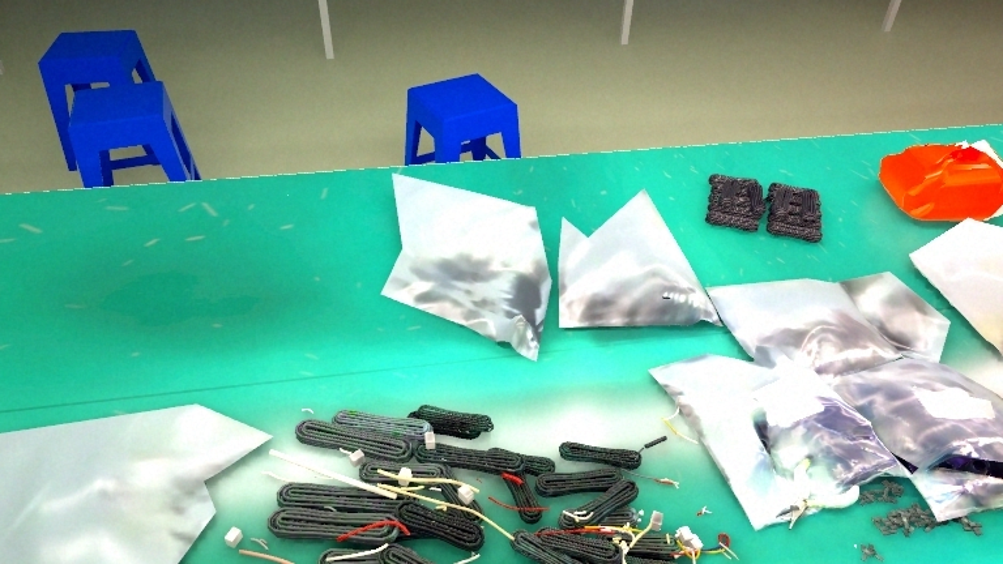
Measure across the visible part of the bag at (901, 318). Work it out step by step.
Real size ~ 20.6 cm
Endpoints: (852, 278), (941, 351)
Size in the image = sqrt((941 - 852)**2 + (351 - 278)**2) = 115 px
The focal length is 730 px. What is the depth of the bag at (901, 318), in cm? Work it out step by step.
Distance from the camera = focal length * real size / size in the image = 730 * 20.6 / 115 = 130.8 cm
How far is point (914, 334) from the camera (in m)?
1.291
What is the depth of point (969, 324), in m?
1.347
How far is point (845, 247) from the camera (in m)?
1.522
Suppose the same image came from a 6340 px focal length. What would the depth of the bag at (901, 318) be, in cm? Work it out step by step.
Distance from the camera = focal length * real size / size in the image = 6340 * 20.6 / 115 = 1135.7 cm
